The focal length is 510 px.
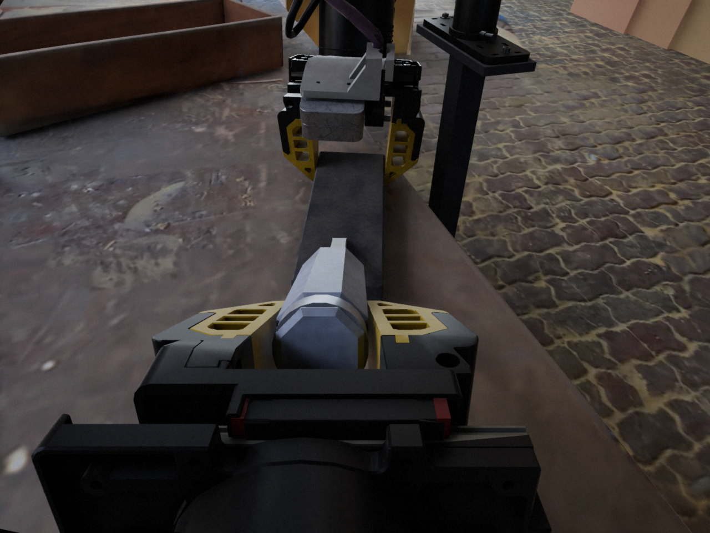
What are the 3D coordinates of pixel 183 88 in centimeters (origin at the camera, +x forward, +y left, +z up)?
(59.1, 20.0, 20.7)

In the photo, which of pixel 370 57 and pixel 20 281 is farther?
pixel 20 281

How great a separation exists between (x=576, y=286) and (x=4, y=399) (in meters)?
1.469

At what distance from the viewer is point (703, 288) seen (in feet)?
4.937

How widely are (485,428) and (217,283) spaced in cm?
26.6

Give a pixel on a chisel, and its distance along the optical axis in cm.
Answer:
(305, 331), 14.6 cm

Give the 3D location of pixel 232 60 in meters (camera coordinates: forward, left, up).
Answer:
(0.615, 0.148, 0.249)

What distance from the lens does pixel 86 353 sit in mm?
293

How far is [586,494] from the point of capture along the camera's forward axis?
23.7cm

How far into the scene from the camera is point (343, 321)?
0.146 meters

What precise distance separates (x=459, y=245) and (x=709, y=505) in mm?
980

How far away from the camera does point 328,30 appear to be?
37.2cm

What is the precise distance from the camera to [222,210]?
41.0 cm

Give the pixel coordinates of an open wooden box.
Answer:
[103,54]

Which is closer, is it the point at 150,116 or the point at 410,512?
the point at 410,512

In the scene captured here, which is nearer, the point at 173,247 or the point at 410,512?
the point at 410,512

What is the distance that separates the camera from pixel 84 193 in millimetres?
424

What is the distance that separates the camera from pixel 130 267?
353 millimetres

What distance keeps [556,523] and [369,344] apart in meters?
0.131
